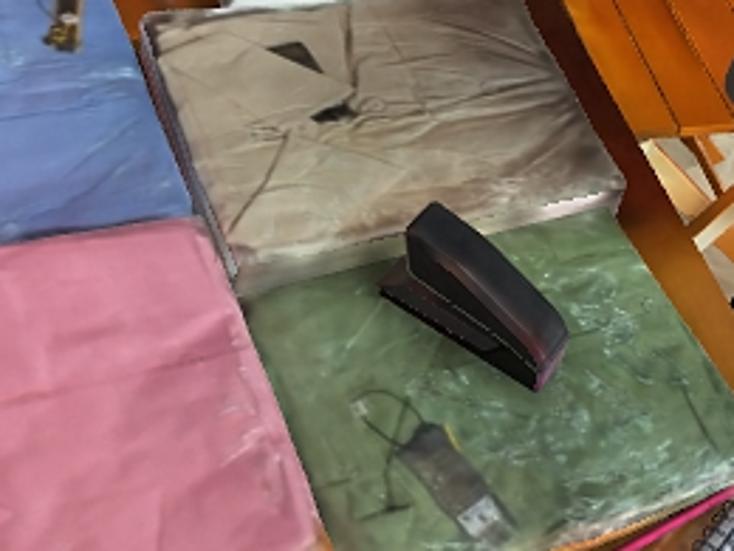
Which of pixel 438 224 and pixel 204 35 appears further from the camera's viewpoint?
pixel 204 35

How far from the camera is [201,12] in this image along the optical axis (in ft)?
3.13

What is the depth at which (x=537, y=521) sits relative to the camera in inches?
29.49

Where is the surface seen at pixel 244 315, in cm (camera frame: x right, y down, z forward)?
(-7.8, 2.5, 81.9)

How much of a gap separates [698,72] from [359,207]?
0.81m

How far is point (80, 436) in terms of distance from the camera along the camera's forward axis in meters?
0.73

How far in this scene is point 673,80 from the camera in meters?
1.49

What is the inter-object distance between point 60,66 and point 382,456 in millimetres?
372

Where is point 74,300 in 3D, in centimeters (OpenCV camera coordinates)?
(-17.4, 1.4, 78.0)

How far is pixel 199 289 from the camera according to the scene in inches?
31.45

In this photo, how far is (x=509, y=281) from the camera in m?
0.78

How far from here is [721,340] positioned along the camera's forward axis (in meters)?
0.88

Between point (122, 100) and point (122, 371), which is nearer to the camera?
point (122, 371)

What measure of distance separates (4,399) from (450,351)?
27.0cm

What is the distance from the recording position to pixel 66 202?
829 millimetres

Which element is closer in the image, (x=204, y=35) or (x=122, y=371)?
(x=122, y=371)

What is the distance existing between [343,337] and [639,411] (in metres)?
0.20
